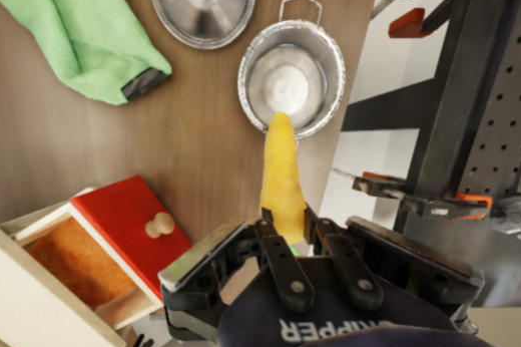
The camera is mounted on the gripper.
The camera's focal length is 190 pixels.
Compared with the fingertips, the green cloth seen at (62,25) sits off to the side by 204 mm left.
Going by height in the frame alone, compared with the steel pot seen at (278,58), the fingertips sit lower.
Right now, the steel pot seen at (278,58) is 157 mm from the gripper tips.
